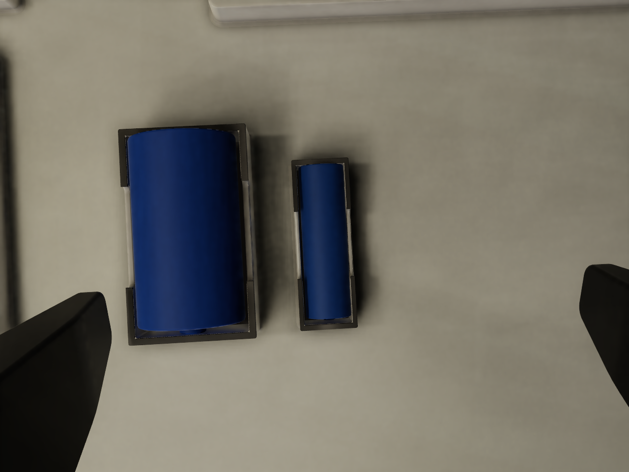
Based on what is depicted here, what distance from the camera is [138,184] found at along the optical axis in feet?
0.581

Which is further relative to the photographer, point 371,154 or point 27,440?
point 371,154

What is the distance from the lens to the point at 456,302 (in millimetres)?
208

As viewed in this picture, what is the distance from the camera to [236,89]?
0.207 metres

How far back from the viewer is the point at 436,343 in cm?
20.8

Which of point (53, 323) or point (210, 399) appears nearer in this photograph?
point (53, 323)

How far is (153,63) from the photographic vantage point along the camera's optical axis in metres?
0.206

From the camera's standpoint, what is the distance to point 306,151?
20.8 cm

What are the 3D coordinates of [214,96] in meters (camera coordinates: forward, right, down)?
(0.207, -0.034, -0.047)

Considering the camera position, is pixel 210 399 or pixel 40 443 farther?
pixel 210 399

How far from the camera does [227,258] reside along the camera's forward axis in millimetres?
180

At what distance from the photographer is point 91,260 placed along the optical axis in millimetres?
204

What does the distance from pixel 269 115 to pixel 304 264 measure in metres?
0.053

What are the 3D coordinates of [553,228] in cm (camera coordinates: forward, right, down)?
(21.0, 8.2, -0.2)

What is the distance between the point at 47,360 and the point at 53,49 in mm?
152

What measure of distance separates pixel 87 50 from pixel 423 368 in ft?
0.514

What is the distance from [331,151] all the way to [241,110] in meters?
0.034

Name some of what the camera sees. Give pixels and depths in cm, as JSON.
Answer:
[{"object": "large blue cylinder", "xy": [183, 191], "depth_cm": 17.3}, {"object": "thin blue cylinder", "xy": [329, 228], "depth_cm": 19.2}]
